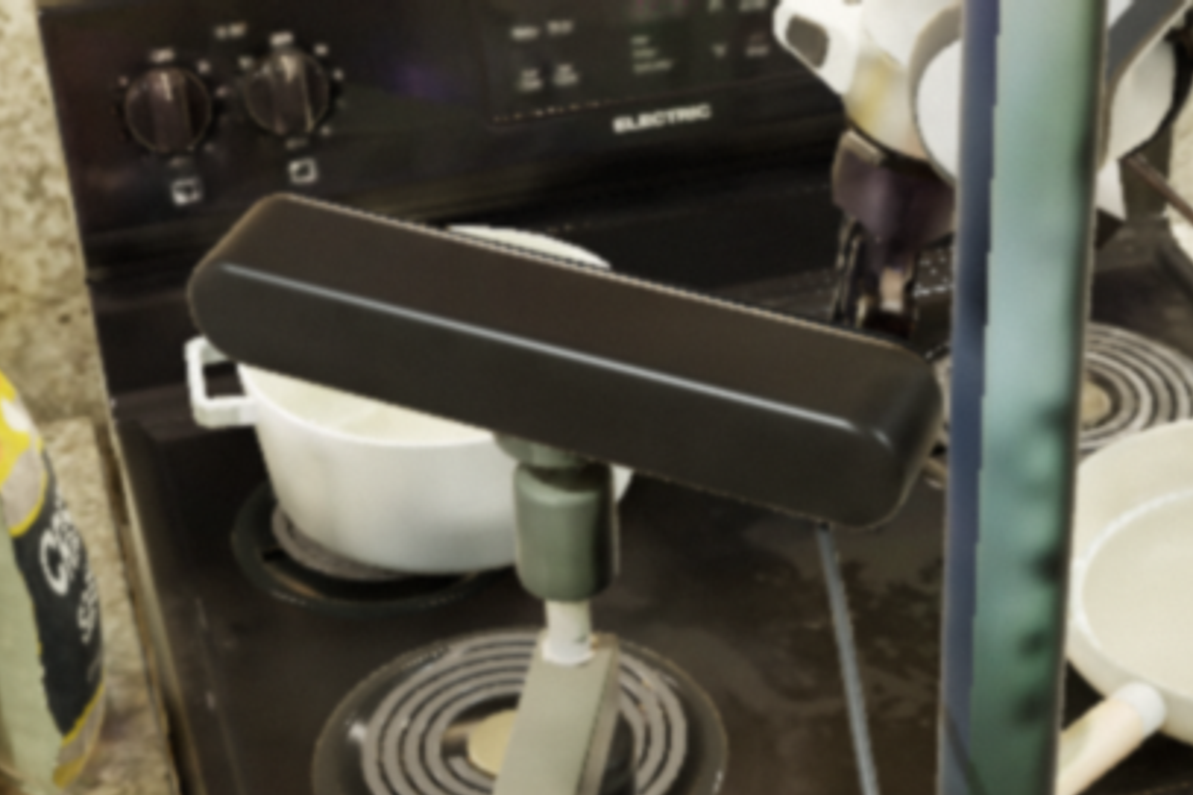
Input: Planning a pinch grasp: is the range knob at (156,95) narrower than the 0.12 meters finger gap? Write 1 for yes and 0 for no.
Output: 1
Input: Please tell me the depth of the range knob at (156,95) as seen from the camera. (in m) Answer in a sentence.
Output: The camera depth at the range knob at (156,95) is 1.61 meters.
